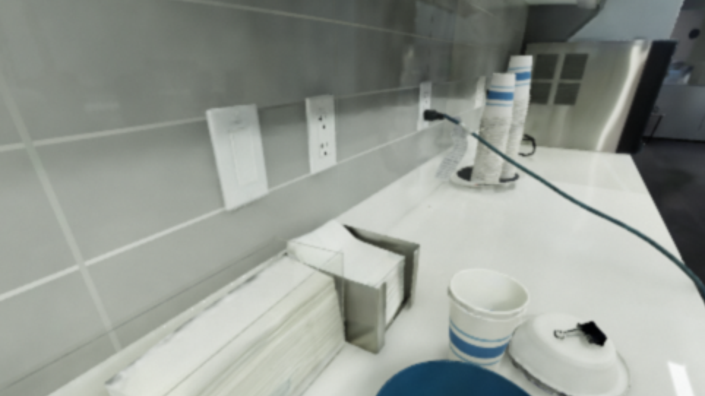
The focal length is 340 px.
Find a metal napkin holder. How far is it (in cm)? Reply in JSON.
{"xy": [372, 307], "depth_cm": 43.4}
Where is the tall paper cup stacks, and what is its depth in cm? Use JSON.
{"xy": [495, 117], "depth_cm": 97.6}
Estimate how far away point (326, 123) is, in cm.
53.0
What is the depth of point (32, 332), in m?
0.273
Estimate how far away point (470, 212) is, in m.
0.921
